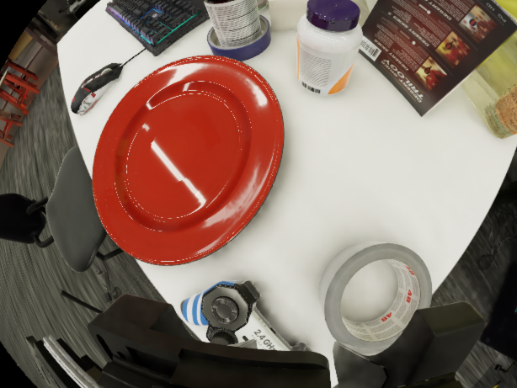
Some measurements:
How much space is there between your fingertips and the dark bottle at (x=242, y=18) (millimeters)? Straight-line range from the fingertips to the dark bottle at (x=242, y=18): 324 mm.
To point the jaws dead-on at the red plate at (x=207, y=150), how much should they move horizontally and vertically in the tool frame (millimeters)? The alignment correction needed for the red plate at (x=207, y=150) in the gripper frame is 100 mm left and 133 mm up.
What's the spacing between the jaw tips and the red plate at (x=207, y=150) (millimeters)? Right now, the red plate at (x=207, y=150) is 210 mm from the gripper tips.
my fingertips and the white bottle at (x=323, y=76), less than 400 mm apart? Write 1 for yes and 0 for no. 1
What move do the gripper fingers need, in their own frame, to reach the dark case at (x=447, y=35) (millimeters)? To touch the dark case at (x=447, y=35), the robot must shift its gripper 157 mm right, 269 mm up and 84 mm forward.
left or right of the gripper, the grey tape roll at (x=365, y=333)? With the gripper as reference, the grey tape roll at (x=365, y=333) sits to the right.
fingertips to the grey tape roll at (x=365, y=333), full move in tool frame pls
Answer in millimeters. Measured from the fingertips in gripper coordinates, the grey tape roll at (x=365, y=333) lies 67 mm right, 32 mm down and 39 mm forward.
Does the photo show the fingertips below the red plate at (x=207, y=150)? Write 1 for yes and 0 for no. 1.
